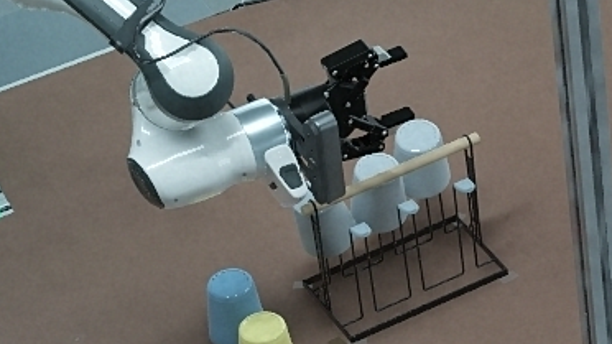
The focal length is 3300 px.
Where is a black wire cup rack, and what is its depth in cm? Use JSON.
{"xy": [471, 185], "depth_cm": 409.6}
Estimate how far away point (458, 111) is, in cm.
448.7
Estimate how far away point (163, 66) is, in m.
3.762
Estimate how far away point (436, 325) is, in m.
4.135
